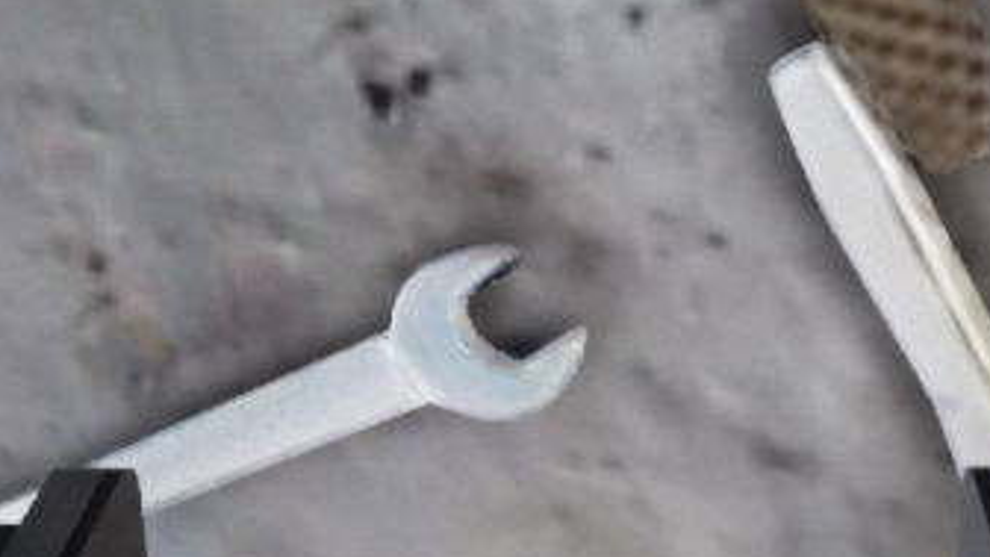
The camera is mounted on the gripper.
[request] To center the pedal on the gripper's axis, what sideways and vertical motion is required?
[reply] 1.6 inches right, then 1.1 inches up.
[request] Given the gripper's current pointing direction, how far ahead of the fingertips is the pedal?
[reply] 2.6 inches.
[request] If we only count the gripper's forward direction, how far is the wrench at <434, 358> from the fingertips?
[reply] 3.2 inches.
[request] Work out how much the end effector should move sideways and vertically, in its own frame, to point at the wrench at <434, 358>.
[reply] 0.9 inches left, then 1.0 inches down.
